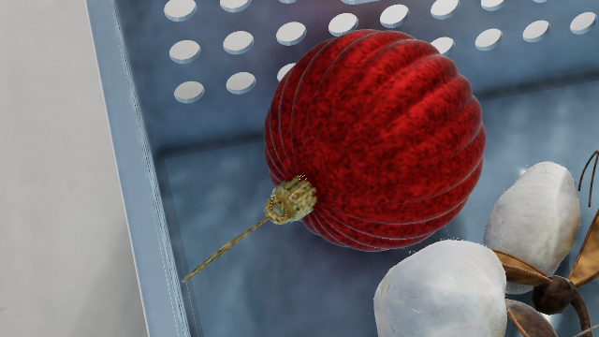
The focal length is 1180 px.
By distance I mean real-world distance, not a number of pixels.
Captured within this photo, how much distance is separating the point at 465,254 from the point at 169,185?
101mm

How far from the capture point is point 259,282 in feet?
1.051

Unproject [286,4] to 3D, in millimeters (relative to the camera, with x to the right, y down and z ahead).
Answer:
(-3, -44, 316)

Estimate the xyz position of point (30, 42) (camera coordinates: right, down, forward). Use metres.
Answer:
(-0.085, -0.040, 0.376)

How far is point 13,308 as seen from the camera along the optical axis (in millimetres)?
317

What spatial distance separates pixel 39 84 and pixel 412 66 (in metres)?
0.130

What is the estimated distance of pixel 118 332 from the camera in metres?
0.313

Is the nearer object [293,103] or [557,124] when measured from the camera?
[293,103]

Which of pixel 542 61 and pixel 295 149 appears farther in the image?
pixel 542 61

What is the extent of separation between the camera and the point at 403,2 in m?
0.326

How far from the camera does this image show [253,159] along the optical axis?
34.6 centimetres

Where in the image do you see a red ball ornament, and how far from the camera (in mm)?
(397, 161), 285 mm

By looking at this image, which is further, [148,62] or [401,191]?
[148,62]

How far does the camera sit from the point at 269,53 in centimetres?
32.8

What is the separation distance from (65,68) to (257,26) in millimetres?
79

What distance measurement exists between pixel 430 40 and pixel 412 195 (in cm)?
6.8

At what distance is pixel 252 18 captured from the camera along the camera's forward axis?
1.040 feet

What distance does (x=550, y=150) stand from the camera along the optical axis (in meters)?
0.349
